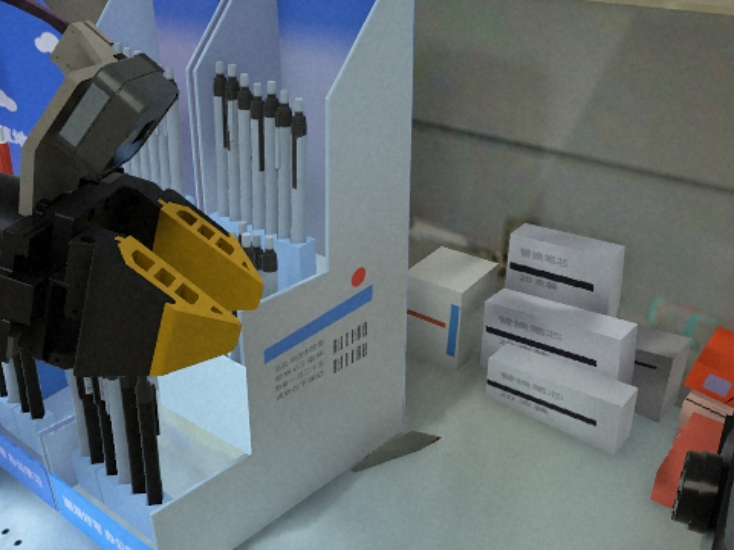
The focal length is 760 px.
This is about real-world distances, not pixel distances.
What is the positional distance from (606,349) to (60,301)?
1.564 feet

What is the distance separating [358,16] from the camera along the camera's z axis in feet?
1.750

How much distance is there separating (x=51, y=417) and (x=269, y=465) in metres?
0.195

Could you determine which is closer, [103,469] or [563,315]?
[103,469]

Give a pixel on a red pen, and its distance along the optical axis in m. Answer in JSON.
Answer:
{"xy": [0, 152], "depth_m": 0.568}

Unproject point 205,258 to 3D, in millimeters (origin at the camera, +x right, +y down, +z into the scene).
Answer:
(-78, -8, 362)

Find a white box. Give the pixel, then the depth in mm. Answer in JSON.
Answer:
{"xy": [552, 324], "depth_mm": 683}

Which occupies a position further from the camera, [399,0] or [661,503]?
[661,503]

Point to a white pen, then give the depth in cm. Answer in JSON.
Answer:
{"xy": [246, 156], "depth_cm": 54.9}

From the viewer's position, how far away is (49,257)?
31.6cm

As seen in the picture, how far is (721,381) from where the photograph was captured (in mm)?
606

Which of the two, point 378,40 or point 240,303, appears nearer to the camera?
point 240,303

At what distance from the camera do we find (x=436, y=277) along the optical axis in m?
0.736

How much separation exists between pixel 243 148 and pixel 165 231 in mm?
201

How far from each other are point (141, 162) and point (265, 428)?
0.249 m

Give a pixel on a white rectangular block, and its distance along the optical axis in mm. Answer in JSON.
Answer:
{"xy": [543, 262], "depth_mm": 712}

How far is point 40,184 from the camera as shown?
0.313 meters

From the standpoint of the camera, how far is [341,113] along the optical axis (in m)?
0.487

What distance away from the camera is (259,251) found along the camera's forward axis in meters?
0.508

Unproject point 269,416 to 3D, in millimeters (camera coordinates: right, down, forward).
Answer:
(-70, 101, 541)

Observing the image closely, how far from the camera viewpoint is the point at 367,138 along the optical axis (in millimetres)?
513
